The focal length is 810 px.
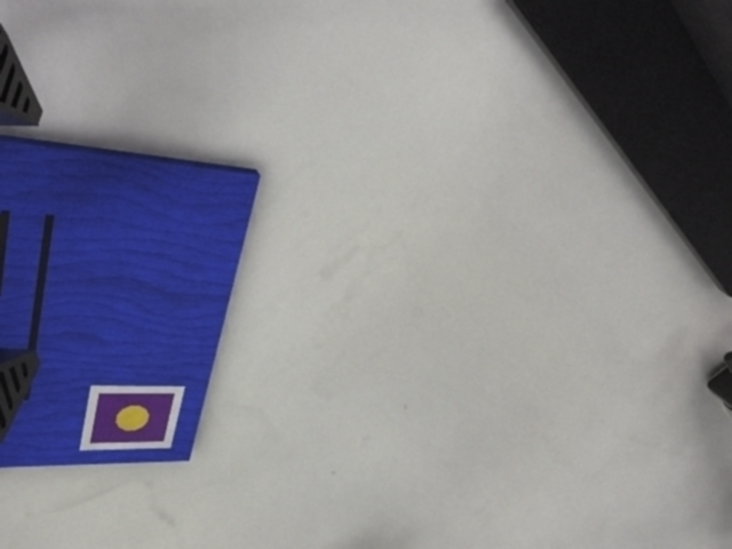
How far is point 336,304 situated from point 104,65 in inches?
4.70

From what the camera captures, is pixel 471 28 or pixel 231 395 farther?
pixel 231 395

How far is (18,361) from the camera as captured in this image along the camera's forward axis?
0.182 metres

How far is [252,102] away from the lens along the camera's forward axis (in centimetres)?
25.0

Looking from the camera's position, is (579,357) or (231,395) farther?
(579,357)

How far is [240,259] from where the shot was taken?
0.909 feet

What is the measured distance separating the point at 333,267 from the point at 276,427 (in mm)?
73

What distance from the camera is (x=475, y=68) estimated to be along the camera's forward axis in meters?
0.273

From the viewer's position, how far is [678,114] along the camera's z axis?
303 mm

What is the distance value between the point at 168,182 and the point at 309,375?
0.102 m

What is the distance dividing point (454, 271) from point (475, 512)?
146mm

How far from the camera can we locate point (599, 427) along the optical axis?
40.1 centimetres

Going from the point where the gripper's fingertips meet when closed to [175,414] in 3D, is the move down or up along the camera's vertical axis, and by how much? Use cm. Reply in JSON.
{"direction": "down", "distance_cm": 6.0}

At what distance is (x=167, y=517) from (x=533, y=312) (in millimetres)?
171

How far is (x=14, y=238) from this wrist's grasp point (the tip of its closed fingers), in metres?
0.043

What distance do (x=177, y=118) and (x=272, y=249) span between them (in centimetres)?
5.8

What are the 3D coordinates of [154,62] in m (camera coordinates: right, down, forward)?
(-0.061, -0.061, 0.233)

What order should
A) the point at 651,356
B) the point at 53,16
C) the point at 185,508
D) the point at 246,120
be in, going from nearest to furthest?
the point at 53,16 < the point at 246,120 < the point at 185,508 < the point at 651,356

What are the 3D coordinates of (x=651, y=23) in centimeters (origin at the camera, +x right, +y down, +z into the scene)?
(9.8, -8.6, 27.8)

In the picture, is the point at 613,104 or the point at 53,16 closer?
the point at 53,16

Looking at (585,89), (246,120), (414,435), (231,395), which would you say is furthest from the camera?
(414,435)

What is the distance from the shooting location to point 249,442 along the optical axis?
0.321 meters

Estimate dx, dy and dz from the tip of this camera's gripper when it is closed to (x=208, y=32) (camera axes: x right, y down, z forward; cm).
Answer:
(4.4, -6.1, 3.7)

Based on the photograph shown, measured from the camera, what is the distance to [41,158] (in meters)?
0.230

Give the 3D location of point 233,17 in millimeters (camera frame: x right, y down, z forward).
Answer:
(-38, -74, 235)

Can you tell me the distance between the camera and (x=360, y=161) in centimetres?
27.5
